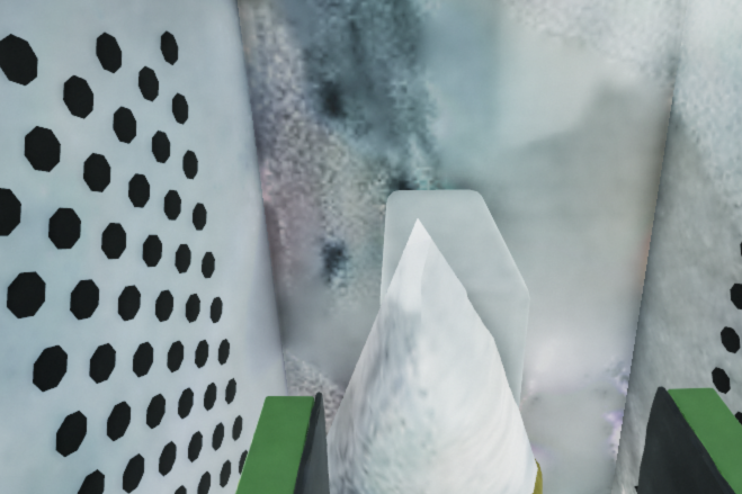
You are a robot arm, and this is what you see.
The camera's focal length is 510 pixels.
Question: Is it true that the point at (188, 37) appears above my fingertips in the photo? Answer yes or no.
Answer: yes

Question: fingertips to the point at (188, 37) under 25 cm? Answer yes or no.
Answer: yes

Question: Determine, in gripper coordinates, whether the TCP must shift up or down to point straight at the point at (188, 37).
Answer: up

